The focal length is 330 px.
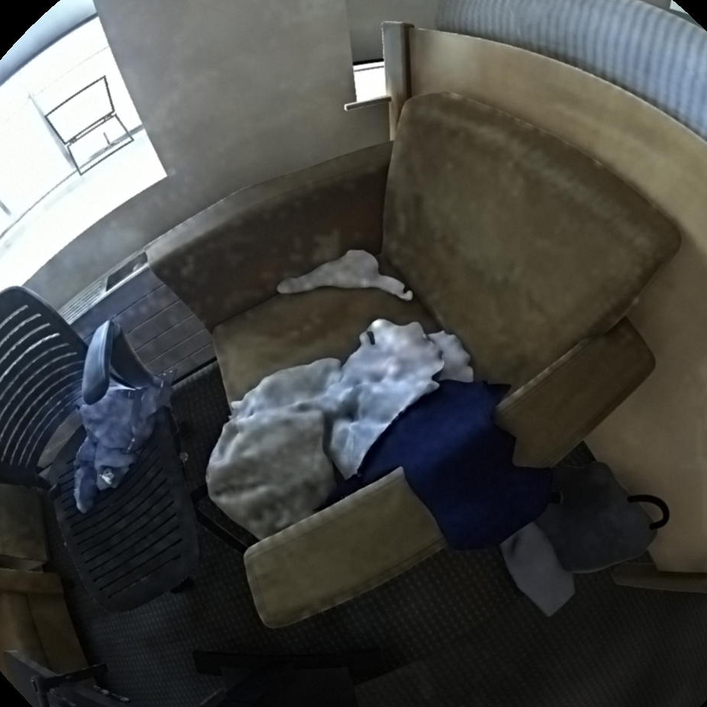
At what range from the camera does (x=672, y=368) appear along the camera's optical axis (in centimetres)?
39.4

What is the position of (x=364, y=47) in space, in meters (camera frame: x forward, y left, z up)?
(0.884, -0.027, 1.186)

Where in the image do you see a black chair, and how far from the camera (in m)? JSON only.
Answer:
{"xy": [156, 515], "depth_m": 0.549}

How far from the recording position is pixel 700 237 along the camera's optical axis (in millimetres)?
258

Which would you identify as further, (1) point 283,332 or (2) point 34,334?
(1) point 283,332

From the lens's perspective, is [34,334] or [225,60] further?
[225,60]

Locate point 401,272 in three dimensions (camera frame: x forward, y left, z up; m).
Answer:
(0.811, -0.121, 0.206)

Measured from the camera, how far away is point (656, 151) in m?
0.261

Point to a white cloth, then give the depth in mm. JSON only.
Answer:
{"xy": [352, 274], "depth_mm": 772}

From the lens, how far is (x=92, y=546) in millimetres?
510

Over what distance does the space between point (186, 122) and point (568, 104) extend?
79.7 cm

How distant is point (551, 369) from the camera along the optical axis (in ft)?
1.258

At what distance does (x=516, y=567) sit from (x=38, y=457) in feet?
4.414

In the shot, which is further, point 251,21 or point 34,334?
point 251,21

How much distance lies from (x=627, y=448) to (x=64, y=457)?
1464 millimetres

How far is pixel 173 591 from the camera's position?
2.497ft

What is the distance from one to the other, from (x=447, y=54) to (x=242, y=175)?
1.988ft

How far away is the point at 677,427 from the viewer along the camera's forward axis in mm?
406

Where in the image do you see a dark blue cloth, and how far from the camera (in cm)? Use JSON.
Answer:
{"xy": [477, 516], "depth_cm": 30.5}

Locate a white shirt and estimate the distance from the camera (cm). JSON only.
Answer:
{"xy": [385, 384], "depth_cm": 52.5}

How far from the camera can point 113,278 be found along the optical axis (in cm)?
73.9
